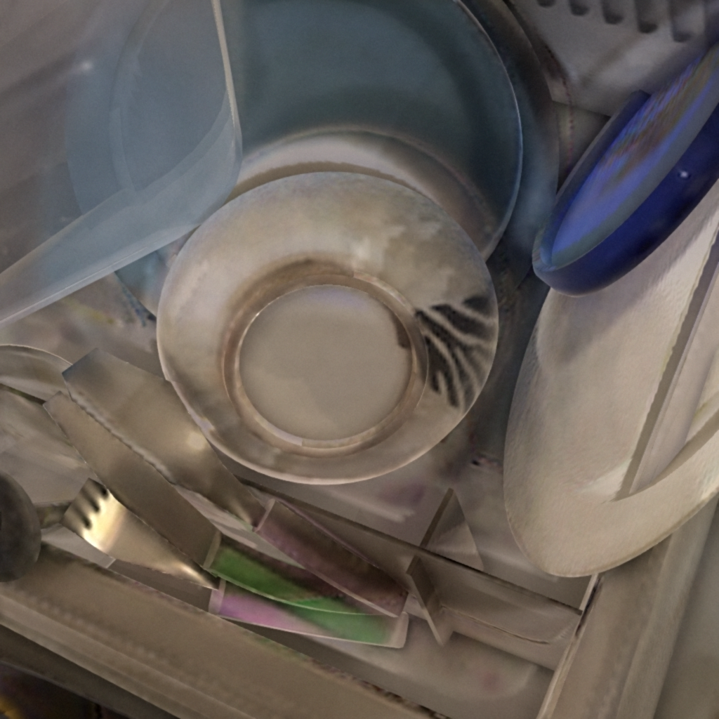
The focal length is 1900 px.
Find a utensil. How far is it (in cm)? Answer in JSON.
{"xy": [161, 411], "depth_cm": 68.3}
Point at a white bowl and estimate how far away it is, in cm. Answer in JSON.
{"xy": [286, 360], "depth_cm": 67.4}
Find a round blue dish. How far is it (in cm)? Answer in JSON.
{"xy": [644, 196], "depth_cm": 69.3}
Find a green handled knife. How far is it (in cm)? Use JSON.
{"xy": [123, 475], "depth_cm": 67.2}
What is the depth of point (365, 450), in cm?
68.5
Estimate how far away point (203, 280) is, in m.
0.683
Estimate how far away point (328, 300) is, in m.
0.669
